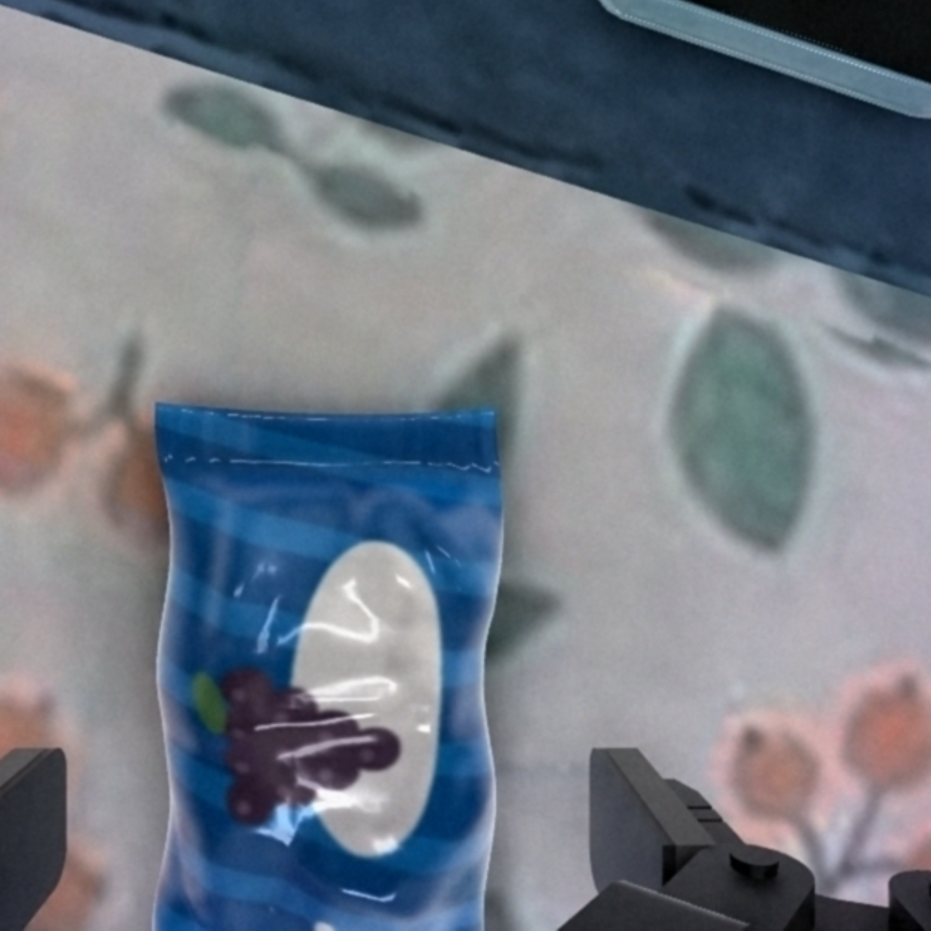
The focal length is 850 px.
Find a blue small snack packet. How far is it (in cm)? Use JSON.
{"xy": [298, 703], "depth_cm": 12.8}
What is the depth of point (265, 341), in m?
0.162
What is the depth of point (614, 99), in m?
0.164
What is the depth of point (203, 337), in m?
0.162
